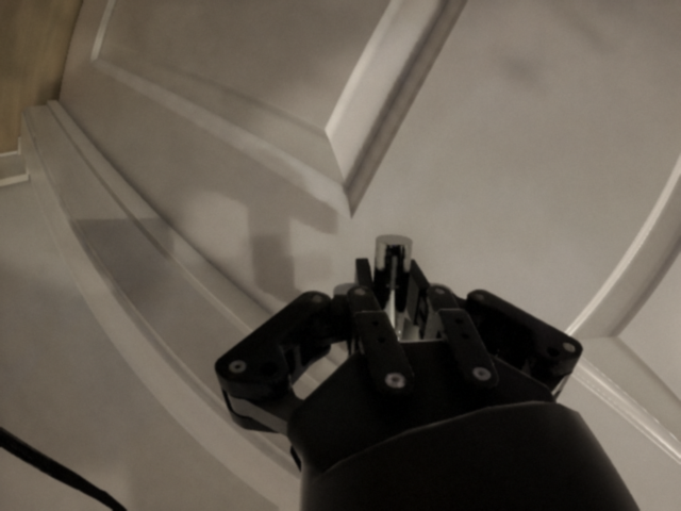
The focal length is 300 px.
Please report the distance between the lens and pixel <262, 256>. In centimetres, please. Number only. 26.4
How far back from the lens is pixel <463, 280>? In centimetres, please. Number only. 19.4
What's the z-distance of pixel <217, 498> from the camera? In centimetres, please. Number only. 22.1
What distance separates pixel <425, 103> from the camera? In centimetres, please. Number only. 17.2
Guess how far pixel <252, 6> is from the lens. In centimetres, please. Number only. 20.1
